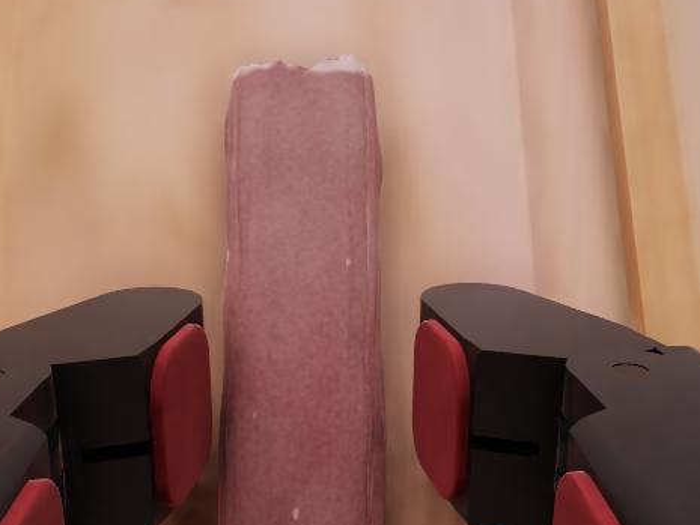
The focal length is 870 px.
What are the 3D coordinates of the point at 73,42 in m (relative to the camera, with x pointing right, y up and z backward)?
(-0.080, 0.063, -0.253)

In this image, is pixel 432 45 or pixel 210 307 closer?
pixel 210 307

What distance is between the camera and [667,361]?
0.15 metres

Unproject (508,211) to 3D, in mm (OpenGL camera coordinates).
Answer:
(43, 14, -241)

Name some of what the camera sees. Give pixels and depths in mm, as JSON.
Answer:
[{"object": "red sanding block", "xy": [280, 257], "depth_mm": 209}]

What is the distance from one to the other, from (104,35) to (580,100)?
5.44 inches

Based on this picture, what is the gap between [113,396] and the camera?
0.16 metres

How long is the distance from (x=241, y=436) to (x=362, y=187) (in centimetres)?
6.8

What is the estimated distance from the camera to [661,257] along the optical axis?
0.761ft

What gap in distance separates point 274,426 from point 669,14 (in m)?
0.16

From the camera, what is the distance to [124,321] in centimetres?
17.8

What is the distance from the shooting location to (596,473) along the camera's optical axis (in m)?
0.12

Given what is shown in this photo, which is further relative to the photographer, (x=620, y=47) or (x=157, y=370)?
(x=620, y=47)

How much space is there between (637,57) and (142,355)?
16.6cm

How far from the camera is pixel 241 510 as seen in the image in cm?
19.1

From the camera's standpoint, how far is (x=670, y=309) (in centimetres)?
22.7

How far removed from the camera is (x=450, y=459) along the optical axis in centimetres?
17.2

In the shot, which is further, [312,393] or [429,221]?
[429,221]
